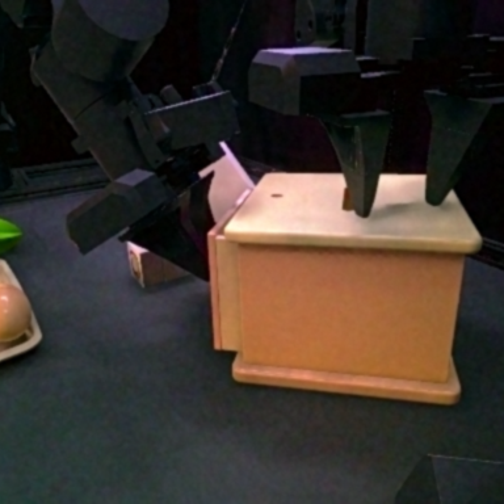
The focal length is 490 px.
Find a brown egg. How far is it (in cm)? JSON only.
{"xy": [8, 319], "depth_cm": 37.9}
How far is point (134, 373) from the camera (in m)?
0.359
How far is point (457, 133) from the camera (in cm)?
30.2
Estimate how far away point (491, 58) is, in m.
0.294
